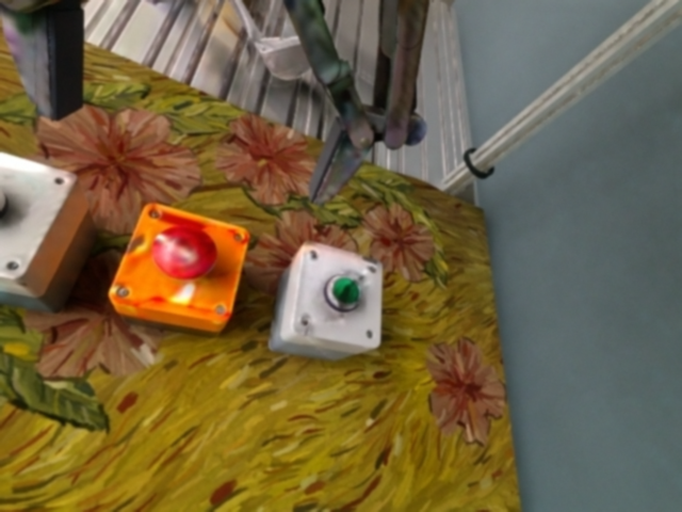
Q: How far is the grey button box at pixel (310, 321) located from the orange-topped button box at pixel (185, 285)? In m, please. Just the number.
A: 0.090
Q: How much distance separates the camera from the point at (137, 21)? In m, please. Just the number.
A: 0.387
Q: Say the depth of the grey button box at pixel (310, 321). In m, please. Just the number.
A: 0.249
